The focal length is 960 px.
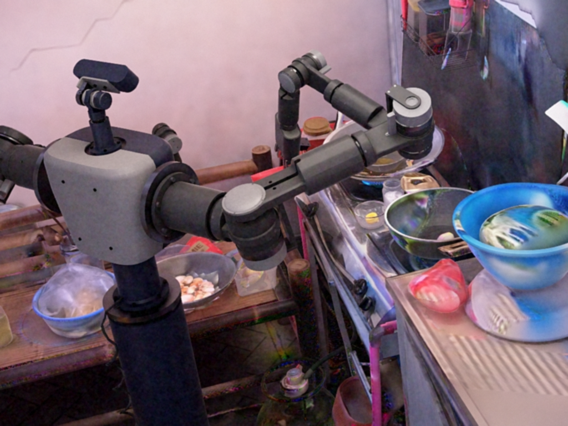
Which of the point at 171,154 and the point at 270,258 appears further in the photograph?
the point at 171,154

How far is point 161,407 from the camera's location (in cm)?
233.5

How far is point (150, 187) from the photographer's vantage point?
6.474 ft

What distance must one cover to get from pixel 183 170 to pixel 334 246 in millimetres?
604

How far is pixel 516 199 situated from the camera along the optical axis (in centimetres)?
202.7

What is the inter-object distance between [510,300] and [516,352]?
0.118m

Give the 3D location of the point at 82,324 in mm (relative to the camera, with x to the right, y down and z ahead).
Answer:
(-595, 328, 2844)

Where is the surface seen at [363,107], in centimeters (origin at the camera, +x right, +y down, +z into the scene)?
(16.6, -22.0, 201.0)

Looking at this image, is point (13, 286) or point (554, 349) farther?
point (13, 286)

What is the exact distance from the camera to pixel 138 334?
222.7 centimetres

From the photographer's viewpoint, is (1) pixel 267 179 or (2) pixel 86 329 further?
(2) pixel 86 329

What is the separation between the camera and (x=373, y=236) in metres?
2.438

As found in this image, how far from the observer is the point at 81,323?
2.839 meters

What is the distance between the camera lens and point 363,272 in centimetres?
235.6

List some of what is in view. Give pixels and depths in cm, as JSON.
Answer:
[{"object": "gas hose", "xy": [343, 348], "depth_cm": 277.2}]

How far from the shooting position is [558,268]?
1856mm

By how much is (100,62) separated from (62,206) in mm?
333

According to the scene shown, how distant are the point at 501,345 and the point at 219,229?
0.593 m
